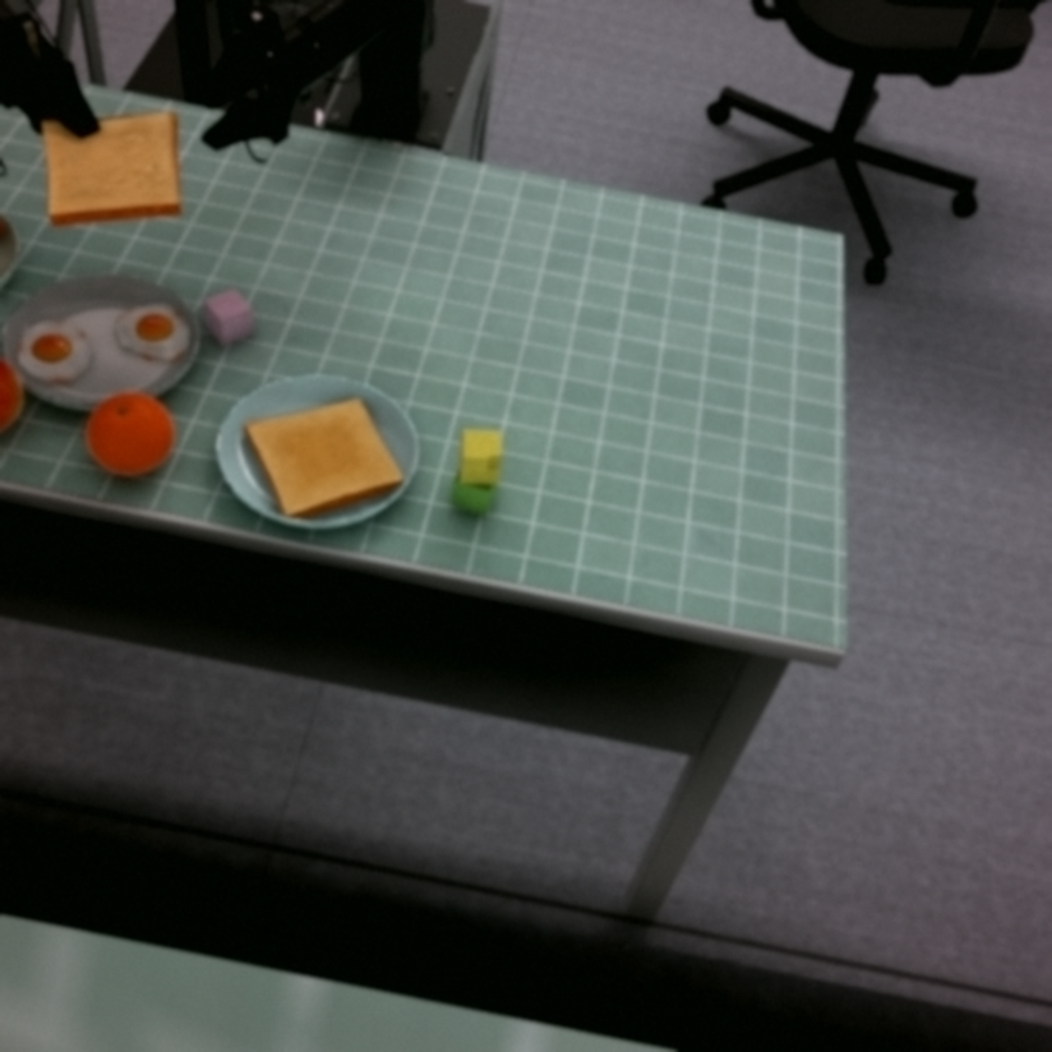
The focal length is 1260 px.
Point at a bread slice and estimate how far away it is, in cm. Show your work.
Pixel: (102, 173)
Opposite edges: (47, 173), (179, 164)
Size in the image = sqrt((179 - 47)^2 + (173 - 164)^2) = 132 px
True size: about 11.1 cm
Distance from the camera = focal length * true size / size in the image = 1260 * 11.1 / 132 = 106.0 cm
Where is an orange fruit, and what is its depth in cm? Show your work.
Pixel: (114, 429)
Opposite edges: (87, 433), (173, 433)
Size in the image = 173 - 87 = 86 px
True size: about 7.2 cm
Distance from the camera = focal length * true size / size in the image = 1260 * 7.2 / 86 = 105.5 cm
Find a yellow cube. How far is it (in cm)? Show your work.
Pixel: (487, 464)
Opposite edges: (480, 430), (480, 482)
Size in the image = 482 - 430 = 52 px
True size: about 4.6 cm
Distance from the camera = focal length * true size / size in the image = 1260 * 4.6 / 52 = 111.5 cm
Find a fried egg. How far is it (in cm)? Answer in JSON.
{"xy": [43, 352], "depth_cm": 118.7}
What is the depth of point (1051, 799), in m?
1.90
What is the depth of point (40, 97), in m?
1.11
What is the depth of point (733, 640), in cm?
111.8
